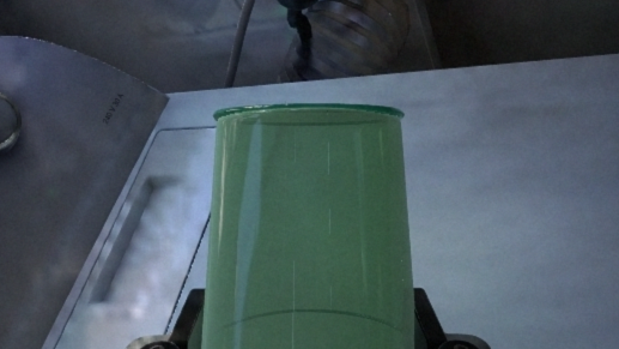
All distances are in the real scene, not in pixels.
How much is the distance from pixel (304, 65) to pixel (447, 175)? 208 mm
How much is the distance from pixel (284, 102) to pixel (127, 79)? 154 mm
How much is the distance from pixel (216, 104) to pixel (602, 155)? 308 mm
How do pixel (304, 65) and pixel (451, 102) compare, which is closer to the camera? Pixel (451, 102)
